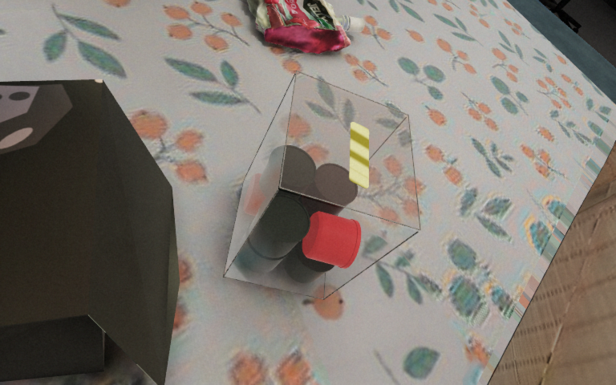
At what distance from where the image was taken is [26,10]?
302mm

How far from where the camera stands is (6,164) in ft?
0.46

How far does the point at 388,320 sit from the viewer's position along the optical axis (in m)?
0.28

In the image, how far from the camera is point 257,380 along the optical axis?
229mm

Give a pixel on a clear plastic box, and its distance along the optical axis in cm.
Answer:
(370, 148), 20.3 cm

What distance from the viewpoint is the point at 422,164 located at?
0.40m

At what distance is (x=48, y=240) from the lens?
0.13 meters

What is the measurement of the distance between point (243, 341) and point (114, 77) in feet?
0.73

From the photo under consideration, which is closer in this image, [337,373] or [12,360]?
[12,360]

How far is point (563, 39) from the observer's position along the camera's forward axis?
0.78 meters

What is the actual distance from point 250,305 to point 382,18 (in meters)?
0.43

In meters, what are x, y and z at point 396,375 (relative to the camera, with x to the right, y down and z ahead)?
(0.060, 0.125, 0.265)

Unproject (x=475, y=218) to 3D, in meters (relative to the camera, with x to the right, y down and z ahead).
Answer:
(0.165, 0.026, 0.383)

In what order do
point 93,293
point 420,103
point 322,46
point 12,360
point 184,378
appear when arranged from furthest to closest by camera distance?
point 420,103, point 322,46, point 184,378, point 12,360, point 93,293

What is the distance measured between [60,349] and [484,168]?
41.6 centimetres

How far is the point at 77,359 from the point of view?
0.18 metres

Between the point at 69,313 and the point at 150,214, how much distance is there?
0.08m

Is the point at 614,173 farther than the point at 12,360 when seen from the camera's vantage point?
Yes
